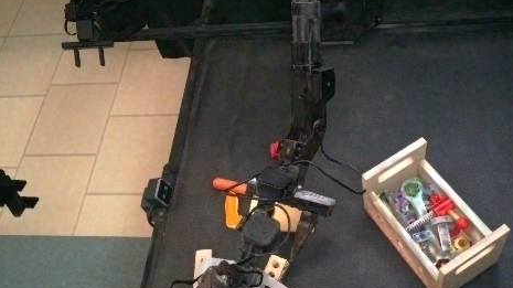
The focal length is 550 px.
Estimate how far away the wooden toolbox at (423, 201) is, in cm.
86.8
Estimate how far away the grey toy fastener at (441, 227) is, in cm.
89.8
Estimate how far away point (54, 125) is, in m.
2.197
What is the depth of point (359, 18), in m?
1.193
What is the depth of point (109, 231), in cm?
191.0
